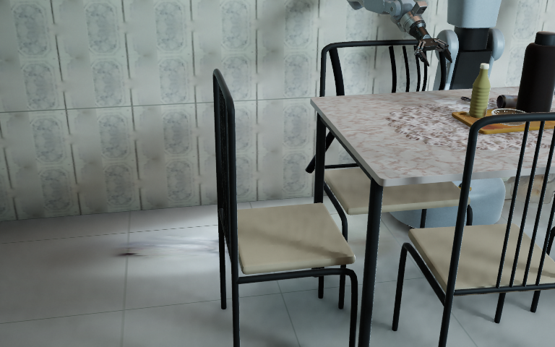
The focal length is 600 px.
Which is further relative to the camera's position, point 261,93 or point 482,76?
point 261,93

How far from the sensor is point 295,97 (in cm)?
299.7

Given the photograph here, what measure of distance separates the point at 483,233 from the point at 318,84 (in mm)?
1286

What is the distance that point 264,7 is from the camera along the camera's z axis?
2792 mm

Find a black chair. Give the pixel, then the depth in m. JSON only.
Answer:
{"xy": [295, 244], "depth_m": 1.919}

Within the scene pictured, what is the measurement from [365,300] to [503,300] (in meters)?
0.667

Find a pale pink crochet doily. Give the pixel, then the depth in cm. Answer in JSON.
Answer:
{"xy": [421, 123], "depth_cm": 200.2}

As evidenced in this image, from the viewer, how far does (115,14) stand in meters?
2.676

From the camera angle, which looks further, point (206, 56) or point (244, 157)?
point (244, 157)

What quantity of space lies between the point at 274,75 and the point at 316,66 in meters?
0.215

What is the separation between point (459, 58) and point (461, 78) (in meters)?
0.100

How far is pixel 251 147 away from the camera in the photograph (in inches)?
120.35

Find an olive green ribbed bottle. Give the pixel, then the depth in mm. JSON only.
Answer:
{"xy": [480, 105], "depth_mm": 2022}

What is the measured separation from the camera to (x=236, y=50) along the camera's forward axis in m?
2.847

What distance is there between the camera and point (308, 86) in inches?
117.64

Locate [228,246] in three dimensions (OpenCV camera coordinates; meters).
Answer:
(-0.155, 0.233, 1.890)

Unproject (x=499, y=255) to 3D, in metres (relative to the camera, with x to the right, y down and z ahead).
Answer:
(0.697, 0.257, 1.867)

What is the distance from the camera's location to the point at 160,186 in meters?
3.046

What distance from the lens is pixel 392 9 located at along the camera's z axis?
227.9 cm

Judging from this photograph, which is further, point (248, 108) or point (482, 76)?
point (248, 108)
